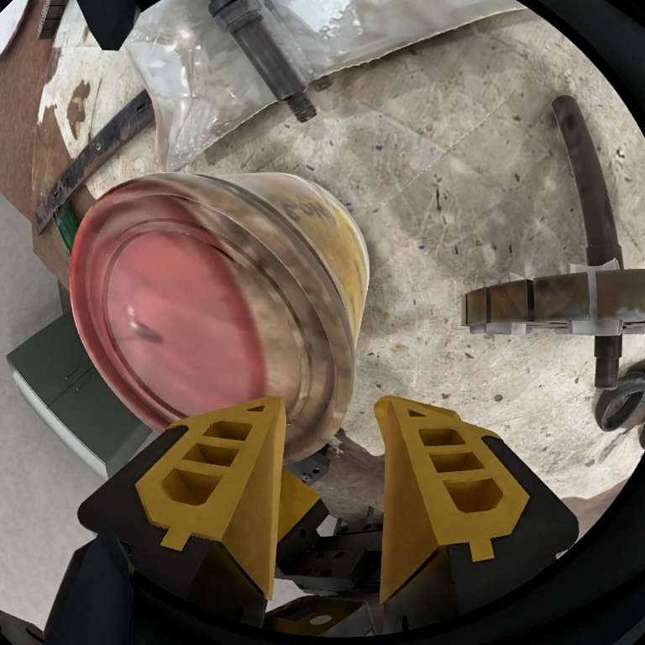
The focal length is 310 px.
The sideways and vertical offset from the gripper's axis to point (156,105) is 10.7 cm left and 11.7 cm up.
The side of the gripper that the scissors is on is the right.
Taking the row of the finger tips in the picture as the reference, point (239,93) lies above it.
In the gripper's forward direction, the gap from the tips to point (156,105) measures 9.9 cm.
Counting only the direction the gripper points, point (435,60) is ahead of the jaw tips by 11.7 cm.
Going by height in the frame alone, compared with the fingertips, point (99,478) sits lower.
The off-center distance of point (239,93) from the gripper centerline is 5.5 cm left.
